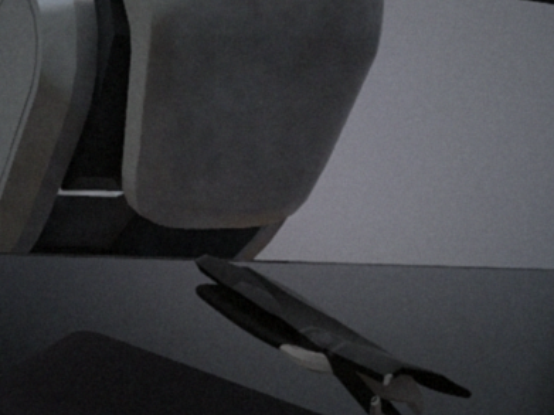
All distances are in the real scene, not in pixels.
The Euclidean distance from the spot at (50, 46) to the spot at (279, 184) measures 17 cm.
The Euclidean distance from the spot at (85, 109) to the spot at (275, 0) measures 14 cm.
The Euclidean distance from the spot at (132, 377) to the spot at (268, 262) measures 22 cm.
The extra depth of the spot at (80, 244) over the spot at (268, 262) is 43 cm.
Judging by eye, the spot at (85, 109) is 67 cm from the camera.
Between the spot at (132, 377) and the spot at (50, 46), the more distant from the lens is the spot at (50, 46).
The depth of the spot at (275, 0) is 63 cm.
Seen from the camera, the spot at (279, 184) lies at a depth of 71 cm.
